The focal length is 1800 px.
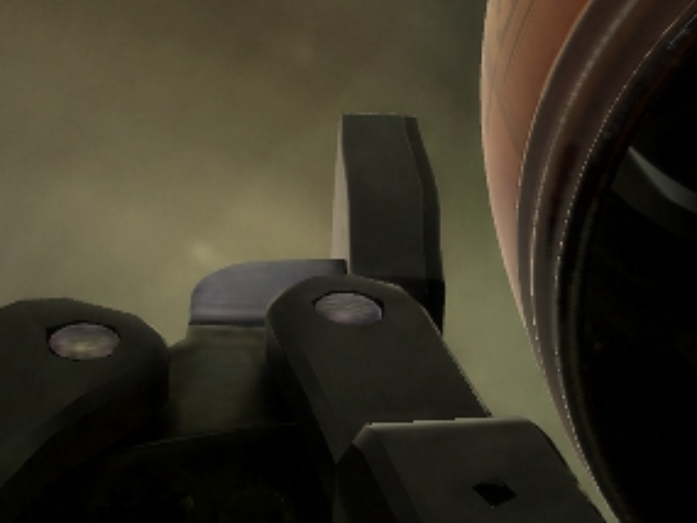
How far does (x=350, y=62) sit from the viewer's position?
10.26 inches

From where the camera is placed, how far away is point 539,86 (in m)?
0.171

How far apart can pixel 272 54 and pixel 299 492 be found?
144 millimetres

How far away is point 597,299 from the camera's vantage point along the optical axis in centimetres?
23.1

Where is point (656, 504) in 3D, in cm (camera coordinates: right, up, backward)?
(3.1, -2.4, -18.3)

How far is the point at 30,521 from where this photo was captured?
0.420ft

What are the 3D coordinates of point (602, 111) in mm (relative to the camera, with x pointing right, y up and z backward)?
(22, 13, -155)

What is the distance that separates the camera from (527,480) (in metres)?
0.100

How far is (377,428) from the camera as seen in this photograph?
0.104m

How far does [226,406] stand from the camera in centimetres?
12.3

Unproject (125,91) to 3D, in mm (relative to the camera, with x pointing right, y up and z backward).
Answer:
(-33, 25, -264)

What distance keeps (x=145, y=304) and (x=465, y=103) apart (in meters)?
0.059

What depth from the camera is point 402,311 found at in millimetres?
126

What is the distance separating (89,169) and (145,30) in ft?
0.079

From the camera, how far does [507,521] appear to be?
0.096 m
